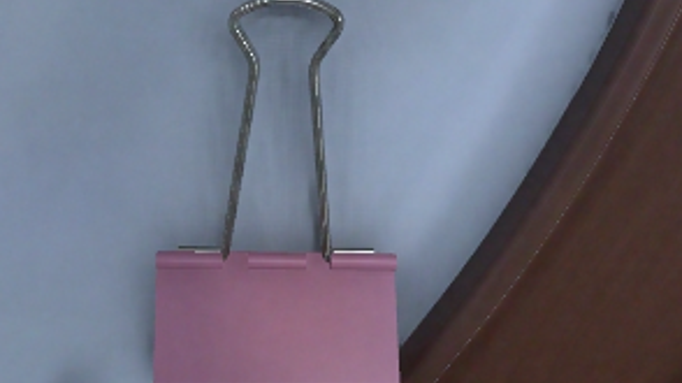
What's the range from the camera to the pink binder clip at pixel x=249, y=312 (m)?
~0.173m
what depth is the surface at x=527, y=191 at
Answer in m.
~0.178m
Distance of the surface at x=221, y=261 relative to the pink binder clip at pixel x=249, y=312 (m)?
~0.012m
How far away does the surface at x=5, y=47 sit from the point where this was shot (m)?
~0.158m
